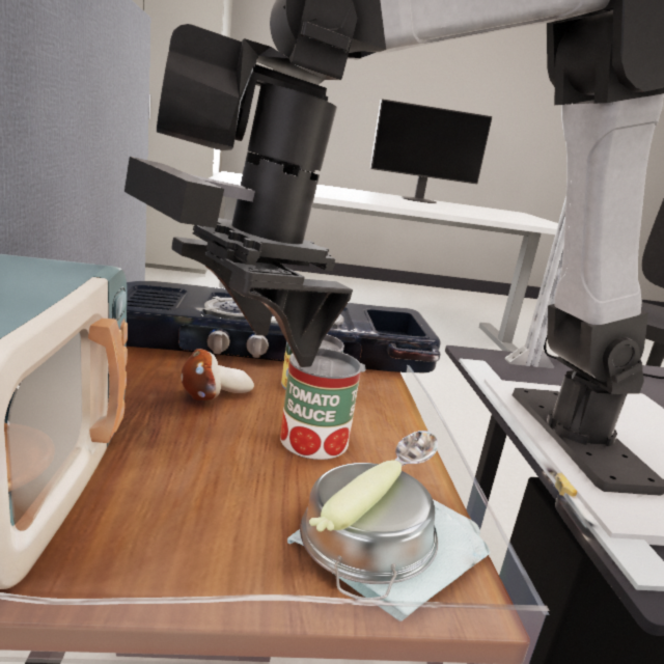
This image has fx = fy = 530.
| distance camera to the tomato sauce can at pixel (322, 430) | 47 centimetres |
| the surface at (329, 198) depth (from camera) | 236 centimetres |
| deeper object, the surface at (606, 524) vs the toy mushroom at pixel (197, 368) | The toy mushroom at pixel (197, 368) |
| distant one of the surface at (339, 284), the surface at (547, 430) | The surface at (547, 430) |
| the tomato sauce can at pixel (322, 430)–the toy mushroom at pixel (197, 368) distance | 15 centimetres |
